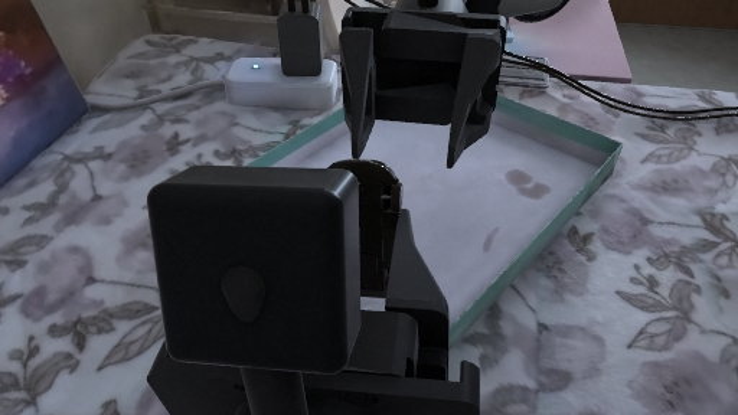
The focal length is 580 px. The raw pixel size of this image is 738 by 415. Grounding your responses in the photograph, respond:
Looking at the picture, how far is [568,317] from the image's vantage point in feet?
1.39

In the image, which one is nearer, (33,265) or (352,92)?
(352,92)

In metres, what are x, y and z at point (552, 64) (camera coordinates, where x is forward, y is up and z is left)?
(0.714, 0.175, -0.225)

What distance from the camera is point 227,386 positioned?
17.7cm

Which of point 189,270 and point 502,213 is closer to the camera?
point 189,270

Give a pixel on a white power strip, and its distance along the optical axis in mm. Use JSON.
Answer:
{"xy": [271, 84], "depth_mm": 622}

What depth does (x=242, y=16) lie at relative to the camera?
799 millimetres

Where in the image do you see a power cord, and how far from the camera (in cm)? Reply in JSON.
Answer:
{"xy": [165, 97], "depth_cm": 64.8}

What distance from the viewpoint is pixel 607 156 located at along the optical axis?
1.770 feet

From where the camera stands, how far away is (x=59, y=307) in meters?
0.43

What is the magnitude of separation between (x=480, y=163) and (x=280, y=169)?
44.5 centimetres

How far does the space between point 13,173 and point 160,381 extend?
1.528 feet

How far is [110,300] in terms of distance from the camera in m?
0.44

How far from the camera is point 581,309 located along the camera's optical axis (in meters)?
0.43

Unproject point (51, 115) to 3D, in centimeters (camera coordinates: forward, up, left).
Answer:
(58.6, 9.2, 31.9)

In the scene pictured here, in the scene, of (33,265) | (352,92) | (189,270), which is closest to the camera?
(189,270)

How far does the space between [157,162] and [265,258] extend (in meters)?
0.49

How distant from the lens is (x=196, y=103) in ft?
2.12

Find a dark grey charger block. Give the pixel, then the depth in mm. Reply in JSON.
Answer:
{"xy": [299, 38], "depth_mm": 602}
